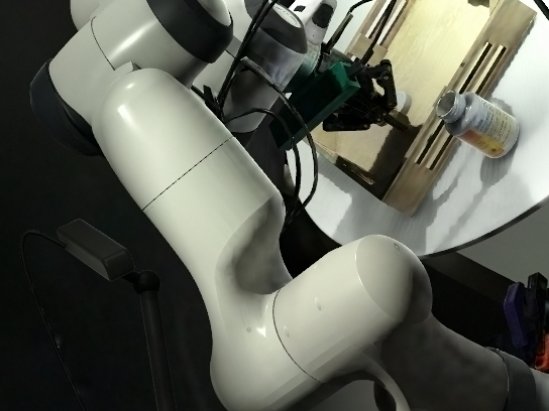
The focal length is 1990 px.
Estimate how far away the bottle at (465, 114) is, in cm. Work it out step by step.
Real span ≈ 10.3 cm
Opposite edges: (439, 99), (513, 143)
Span in the image = √((513 − 439)² + (143 − 99)²) = 86 px
Depth = focal length × real span ÷ span in the image = 1990 × 10.3 ÷ 86 = 238.3 cm
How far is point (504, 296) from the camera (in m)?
3.41
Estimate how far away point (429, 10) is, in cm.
264.2
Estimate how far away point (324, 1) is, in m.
2.42
